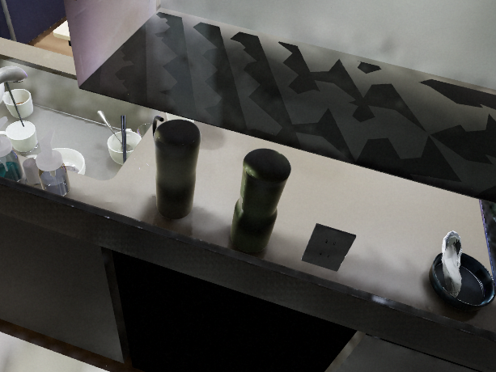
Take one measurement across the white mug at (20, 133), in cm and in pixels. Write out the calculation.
True size ~ 10.7 cm
Edges: (11, 123), (34, 148)
Size in pixels = sqrt((34 - 11)**2 + (148 - 123)**2) = 34 px
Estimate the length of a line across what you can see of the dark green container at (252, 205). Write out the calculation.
True size ~ 8.5 cm
Edges: (239, 194), (277, 206)
Size in pixels = sqrt((277 - 239)**2 + (206 - 194)**2) = 40 px
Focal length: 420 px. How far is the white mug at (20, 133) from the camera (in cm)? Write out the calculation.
Distance from the camera = focal length * true size / size in pixels = 420 * 10.7 / 34 = 132.2 cm
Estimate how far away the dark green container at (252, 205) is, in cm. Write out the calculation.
Distance from the camera = focal length * true size / size in pixels = 420 * 8.5 / 40 = 89.2 cm
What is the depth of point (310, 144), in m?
0.635
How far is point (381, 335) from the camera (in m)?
0.905
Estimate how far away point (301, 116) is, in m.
0.681
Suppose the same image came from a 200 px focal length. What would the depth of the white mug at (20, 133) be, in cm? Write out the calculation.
Distance from the camera = focal length * true size / size in pixels = 200 * 10.7 / 34 = 62.9 cm
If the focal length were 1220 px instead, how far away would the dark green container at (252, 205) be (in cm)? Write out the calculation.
Distance from the camera = focal length * true size / size in pixels = 1220 * 8.5 / 40 = 259.2 cm
